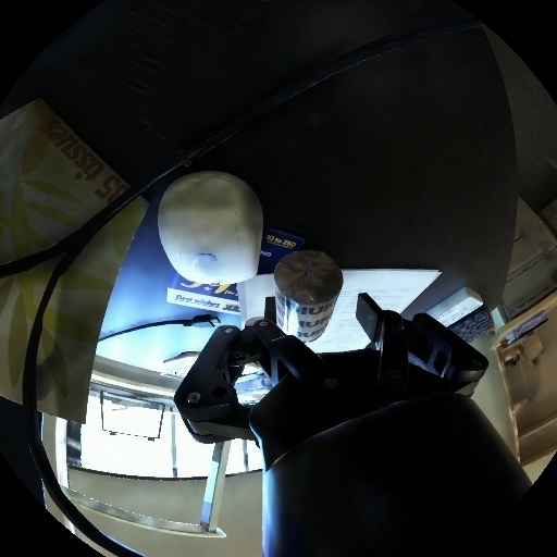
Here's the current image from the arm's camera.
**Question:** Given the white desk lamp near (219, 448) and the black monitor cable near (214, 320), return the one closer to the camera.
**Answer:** the black monitor cable

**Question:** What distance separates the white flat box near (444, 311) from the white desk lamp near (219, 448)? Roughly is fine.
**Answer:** 49 cm

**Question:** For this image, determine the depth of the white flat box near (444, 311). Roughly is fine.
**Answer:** 28 cm

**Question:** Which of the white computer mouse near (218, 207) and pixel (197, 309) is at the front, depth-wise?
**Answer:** the white computer mouse near (218, 207)

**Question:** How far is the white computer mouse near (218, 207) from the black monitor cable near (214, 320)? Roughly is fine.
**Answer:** 18 cm

